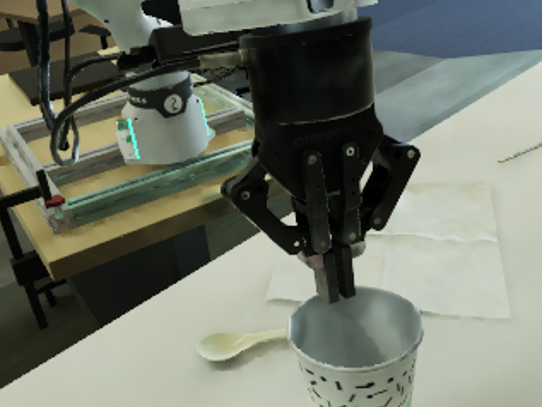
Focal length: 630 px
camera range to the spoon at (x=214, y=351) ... 57.7 cm
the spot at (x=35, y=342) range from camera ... 196.6 cm
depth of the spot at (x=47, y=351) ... 192.3 cm
